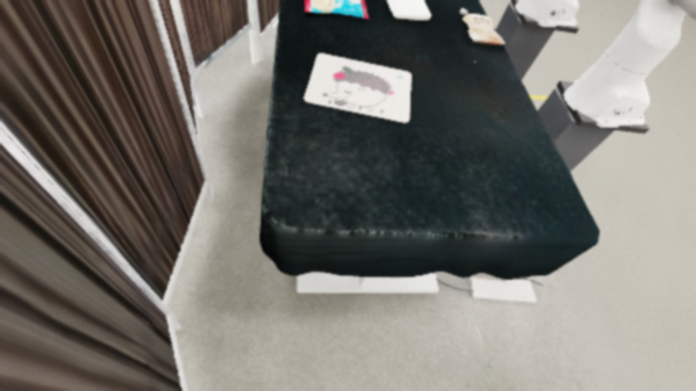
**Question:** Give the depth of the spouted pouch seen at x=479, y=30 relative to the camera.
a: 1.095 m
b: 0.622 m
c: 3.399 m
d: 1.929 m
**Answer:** a

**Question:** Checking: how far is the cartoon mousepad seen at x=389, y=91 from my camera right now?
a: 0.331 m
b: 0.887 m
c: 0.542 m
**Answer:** b

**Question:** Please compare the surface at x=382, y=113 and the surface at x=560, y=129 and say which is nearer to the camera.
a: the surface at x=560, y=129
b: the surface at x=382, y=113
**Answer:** b

